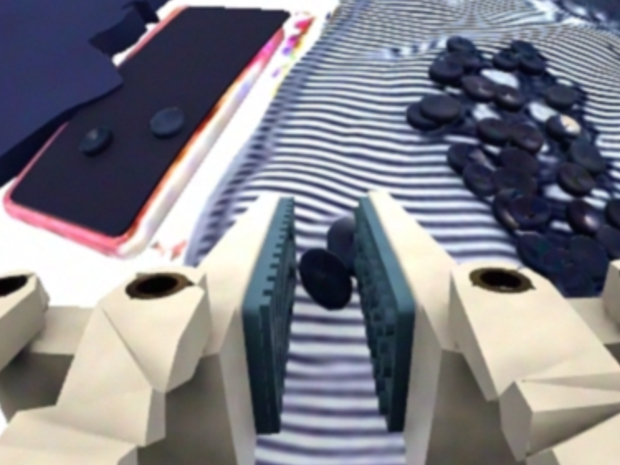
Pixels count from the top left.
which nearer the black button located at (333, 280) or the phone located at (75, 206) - The black button.
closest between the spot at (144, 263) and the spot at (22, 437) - The spot at (22, 437).
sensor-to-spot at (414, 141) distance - 164 millimetres.
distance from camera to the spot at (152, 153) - 164 millimetres.
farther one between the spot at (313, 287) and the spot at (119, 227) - The spot at (119, 227).
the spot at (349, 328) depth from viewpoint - 118 millimetres.
